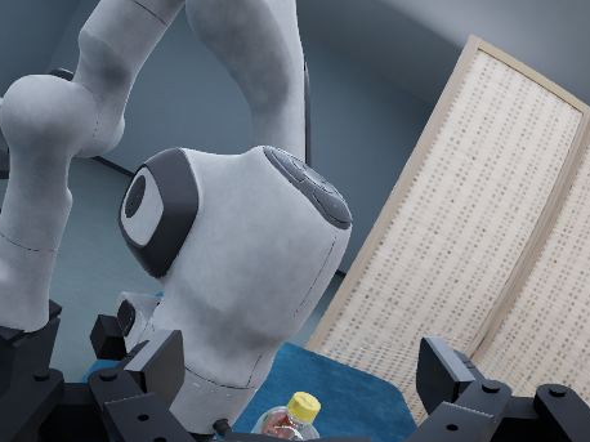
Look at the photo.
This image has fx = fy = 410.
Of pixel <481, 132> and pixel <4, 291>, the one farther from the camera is pixel <481, 132>.
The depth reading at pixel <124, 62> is 51cm.
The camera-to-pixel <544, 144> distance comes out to 105cm.
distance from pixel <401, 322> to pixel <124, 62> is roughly 98cm
